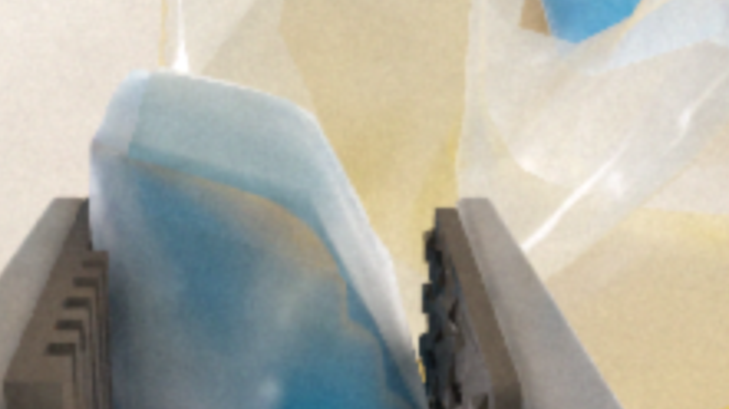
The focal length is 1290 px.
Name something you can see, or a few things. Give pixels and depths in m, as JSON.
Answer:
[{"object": "blue wax chunk", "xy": [209, 225], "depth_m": 0.104}]

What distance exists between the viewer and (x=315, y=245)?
10.4 centimetres

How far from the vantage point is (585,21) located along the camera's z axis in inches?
10.94

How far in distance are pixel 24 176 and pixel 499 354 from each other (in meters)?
0.295

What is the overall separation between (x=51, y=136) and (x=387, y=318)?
0.844ft

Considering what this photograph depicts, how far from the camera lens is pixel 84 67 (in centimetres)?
34.0

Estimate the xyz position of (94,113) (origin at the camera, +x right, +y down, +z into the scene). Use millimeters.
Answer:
(-73, -25, 346)

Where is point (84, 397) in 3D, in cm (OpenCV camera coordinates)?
(-2.1, 1.5, 9.6)

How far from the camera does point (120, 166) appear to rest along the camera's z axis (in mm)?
105

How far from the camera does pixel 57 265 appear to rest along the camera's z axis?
104 mm

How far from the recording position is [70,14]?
0.333m

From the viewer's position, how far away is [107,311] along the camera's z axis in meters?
0.107

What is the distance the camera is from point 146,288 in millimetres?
106
